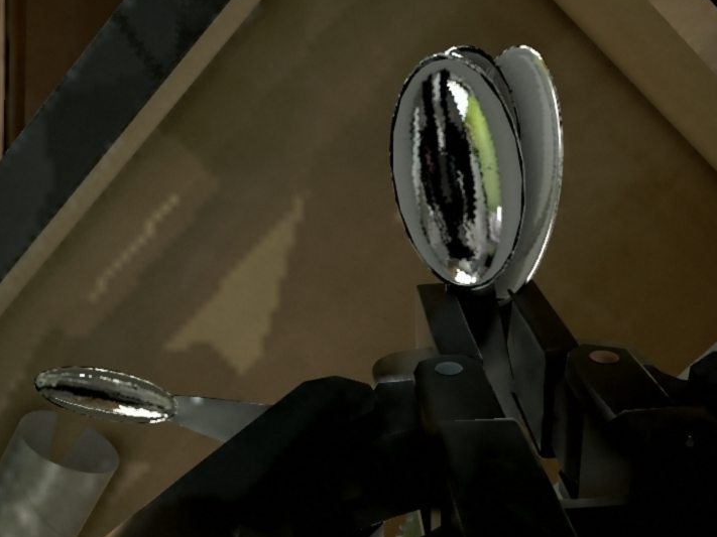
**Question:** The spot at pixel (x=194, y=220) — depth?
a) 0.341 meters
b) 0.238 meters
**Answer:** a)

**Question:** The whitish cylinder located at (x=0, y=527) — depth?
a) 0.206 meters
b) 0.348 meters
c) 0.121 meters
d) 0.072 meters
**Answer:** b)

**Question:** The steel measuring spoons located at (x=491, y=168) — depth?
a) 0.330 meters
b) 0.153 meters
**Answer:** b)

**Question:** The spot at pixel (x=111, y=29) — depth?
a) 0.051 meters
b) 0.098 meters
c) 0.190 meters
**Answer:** c)

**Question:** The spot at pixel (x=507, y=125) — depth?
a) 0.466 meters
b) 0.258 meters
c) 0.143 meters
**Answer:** c)

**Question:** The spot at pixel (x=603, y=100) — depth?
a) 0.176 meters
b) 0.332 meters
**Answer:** b)

